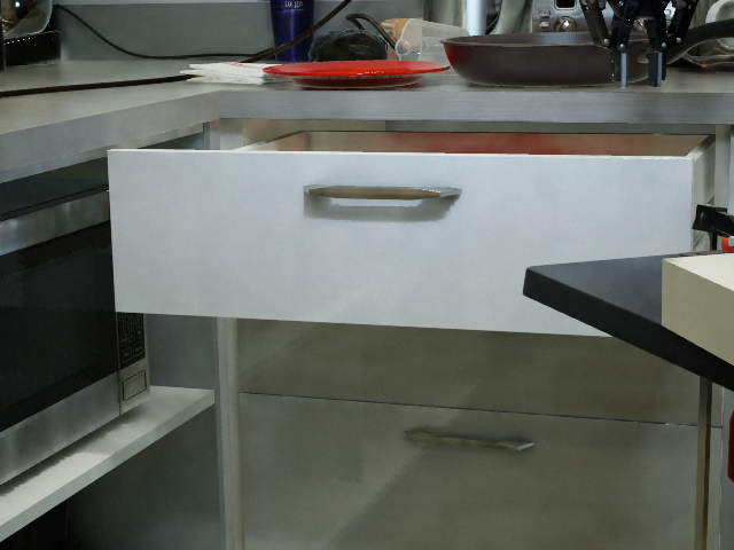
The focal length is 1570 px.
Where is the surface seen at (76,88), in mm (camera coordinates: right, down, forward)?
(-393, -252, 2118)

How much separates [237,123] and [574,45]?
0.48 meters

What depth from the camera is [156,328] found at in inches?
86.74

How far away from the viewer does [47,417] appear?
1836 mm

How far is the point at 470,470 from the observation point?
2124 millimetres

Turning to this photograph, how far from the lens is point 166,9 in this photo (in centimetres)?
281.8

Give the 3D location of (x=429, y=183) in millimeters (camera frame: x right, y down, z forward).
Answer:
(68, -99, 1693)

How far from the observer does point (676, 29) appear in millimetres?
1734

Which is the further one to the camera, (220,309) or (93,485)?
(93,485)

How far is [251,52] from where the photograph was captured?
2780mm

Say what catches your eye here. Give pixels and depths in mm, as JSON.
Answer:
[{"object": "long cord", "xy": [77, 87], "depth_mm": 2119}, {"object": "red plate", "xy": [359, 73], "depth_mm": 2019}, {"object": "dark frying pan", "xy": [569, 48], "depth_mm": 1976}]

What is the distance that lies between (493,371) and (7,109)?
0.72m

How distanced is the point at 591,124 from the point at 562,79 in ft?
2.10

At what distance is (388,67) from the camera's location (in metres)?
2.24

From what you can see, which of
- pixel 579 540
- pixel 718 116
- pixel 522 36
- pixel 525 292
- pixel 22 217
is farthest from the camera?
pixel 522 36

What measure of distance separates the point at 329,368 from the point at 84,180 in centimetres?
42.3

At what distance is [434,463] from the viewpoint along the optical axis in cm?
213.9

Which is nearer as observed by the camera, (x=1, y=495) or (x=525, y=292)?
(x=525, y=292)
